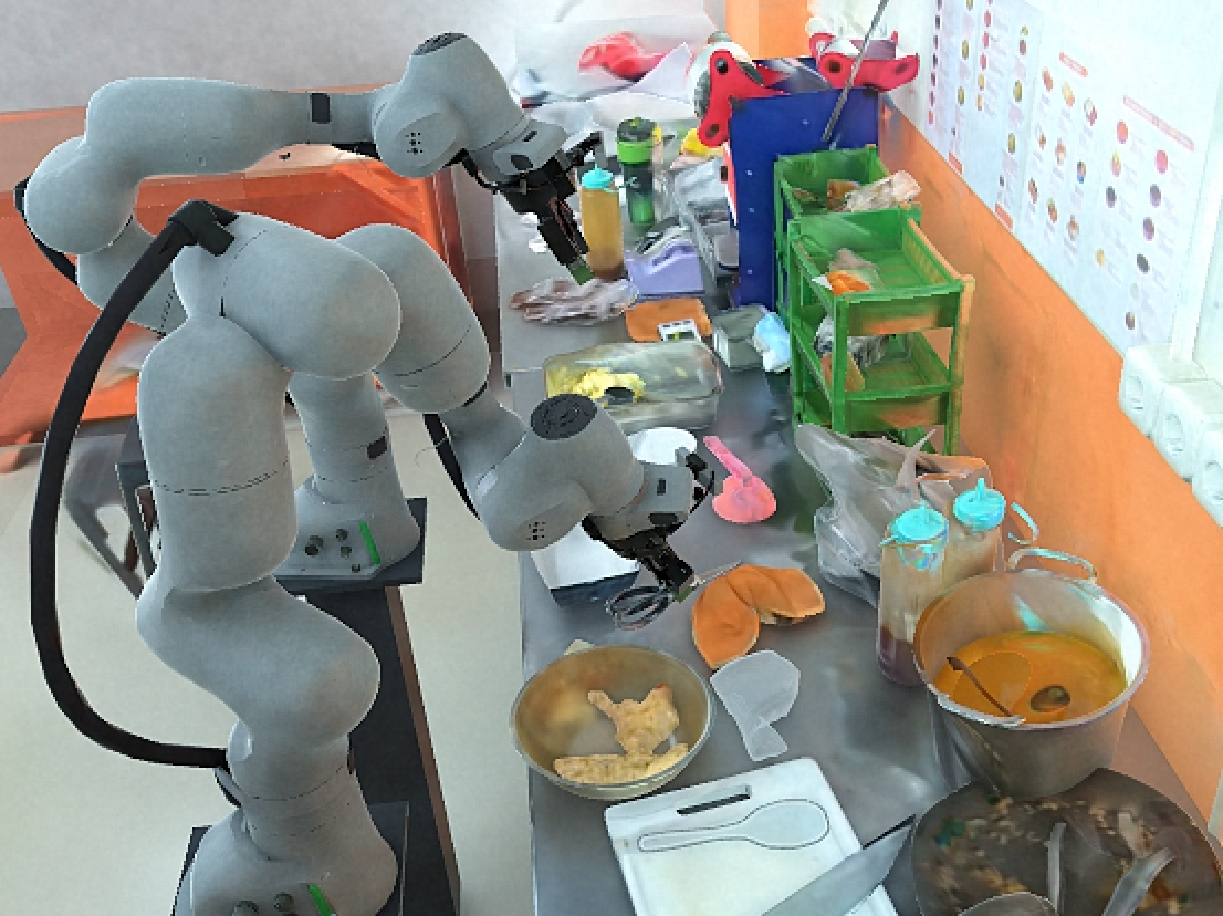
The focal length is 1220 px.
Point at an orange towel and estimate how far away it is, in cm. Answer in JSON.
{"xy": [728, 596], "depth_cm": 162.4}
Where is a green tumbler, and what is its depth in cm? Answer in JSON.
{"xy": [635, 160], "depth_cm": 269.7}
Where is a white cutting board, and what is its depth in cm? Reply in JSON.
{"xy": [684, 897], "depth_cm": 126.6}
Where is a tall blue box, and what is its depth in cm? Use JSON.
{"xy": [768, 118], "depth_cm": 207.0}
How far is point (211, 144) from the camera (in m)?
1.415
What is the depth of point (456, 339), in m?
1.097
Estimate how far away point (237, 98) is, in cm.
142.6
